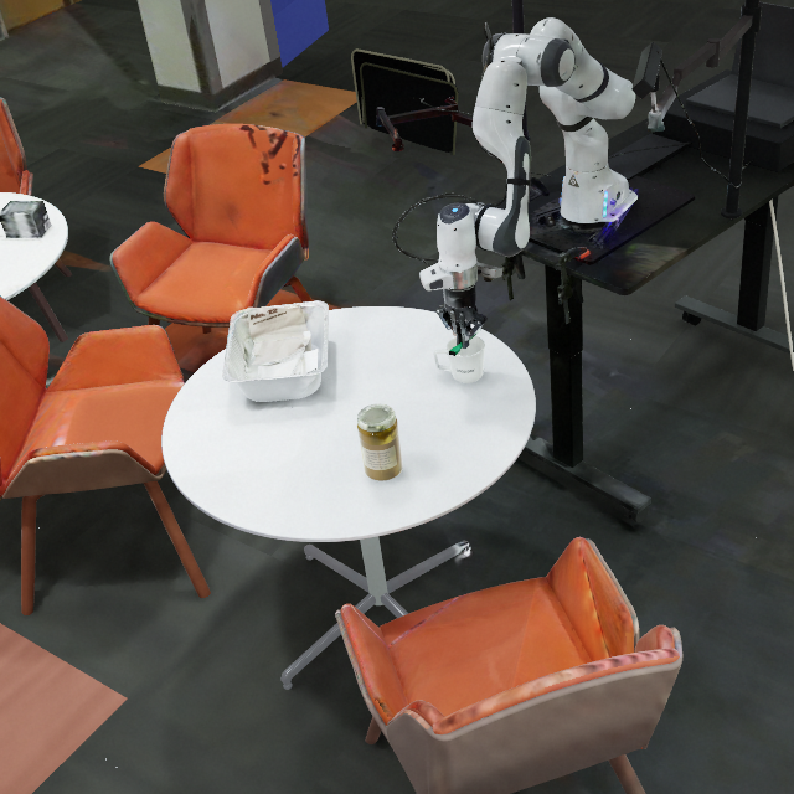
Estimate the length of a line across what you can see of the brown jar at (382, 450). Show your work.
Physical span ≈ 8.7 cm
Opposite edges: (361, 454), (400, 448)
Apparent span = sqrt((400 - 361)^2 + (454 - 448)^2) = 39 px
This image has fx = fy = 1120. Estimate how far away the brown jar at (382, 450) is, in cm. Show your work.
Distance = focal length * physical span / apparent span = 1120 * 8.7 / 39 = 249.8 cm
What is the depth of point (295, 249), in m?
3.821
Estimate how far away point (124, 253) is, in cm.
380.5
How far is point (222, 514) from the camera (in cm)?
246.9
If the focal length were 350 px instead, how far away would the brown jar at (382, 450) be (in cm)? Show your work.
Distance = focal length * physical span / apparent span = 350 * 8.7 / 39 = 78.1 cm
